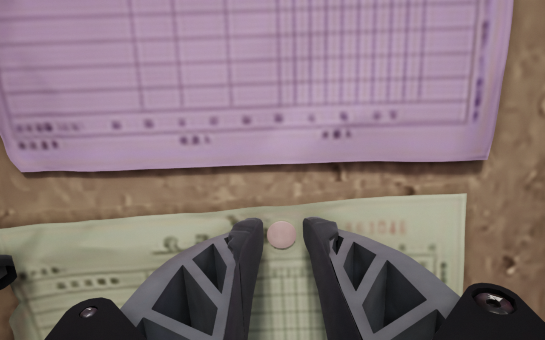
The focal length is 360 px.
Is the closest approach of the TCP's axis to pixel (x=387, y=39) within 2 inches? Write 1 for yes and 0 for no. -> 0
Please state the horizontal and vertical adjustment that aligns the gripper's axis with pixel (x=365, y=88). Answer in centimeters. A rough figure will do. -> The sideways and vertical offset from the gripper's axis to pixel (x=365, y=88) is 3 centimeters right and 5 centimeters up.
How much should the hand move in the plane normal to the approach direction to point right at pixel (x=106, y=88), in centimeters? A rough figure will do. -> The gripper should go 5 centimeters left and 5 centimeters up.
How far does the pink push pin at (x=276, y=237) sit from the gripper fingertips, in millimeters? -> 7 millimeters away.
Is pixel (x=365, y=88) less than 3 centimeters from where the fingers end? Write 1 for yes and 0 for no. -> 0
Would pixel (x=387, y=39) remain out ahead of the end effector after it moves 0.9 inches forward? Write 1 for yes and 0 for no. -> 0
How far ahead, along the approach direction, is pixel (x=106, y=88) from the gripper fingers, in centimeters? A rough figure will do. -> Approx. 1 centimeter.
